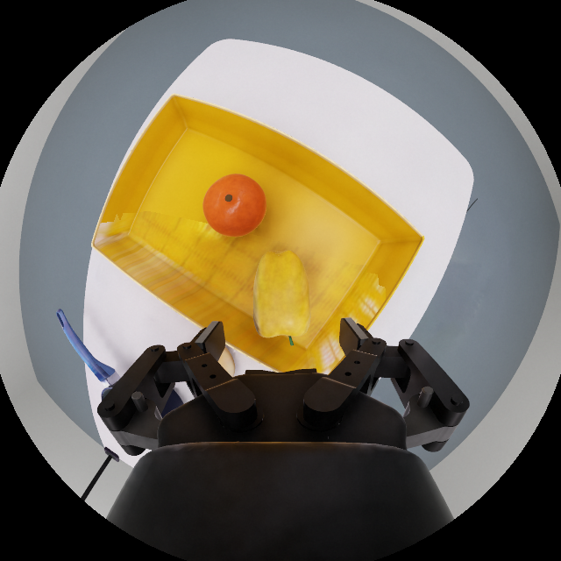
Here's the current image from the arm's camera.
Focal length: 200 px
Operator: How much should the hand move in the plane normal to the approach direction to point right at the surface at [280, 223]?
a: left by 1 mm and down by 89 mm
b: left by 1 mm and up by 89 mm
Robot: b
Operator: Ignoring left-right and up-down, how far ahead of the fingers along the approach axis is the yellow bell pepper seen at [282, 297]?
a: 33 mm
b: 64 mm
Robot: b
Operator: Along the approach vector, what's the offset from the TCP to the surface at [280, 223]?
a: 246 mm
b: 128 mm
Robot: b
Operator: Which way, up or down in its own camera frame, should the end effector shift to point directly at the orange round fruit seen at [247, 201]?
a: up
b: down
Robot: a
